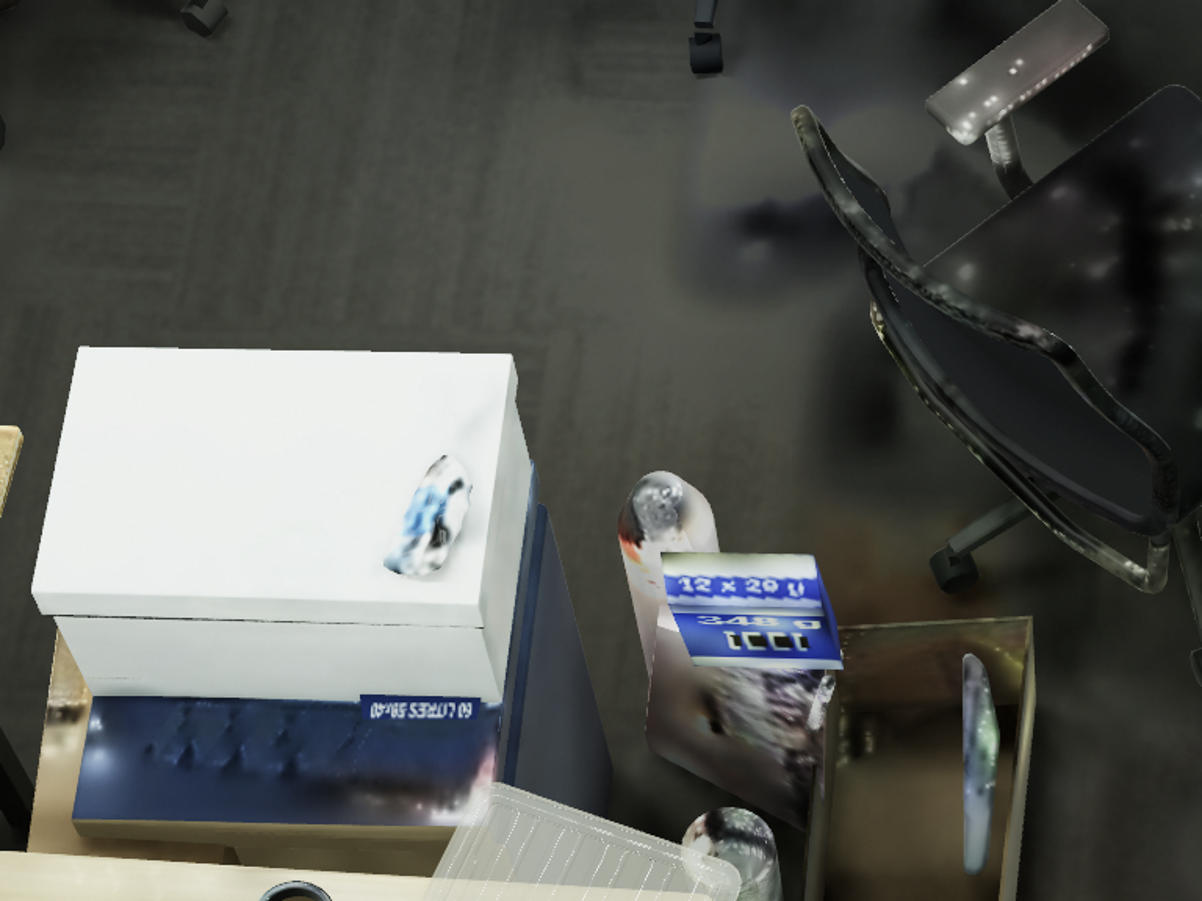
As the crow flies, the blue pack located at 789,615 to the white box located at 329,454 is 0.58 metres.
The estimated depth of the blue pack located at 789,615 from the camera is 4.58 metres.
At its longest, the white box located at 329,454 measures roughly 0.51 metres.
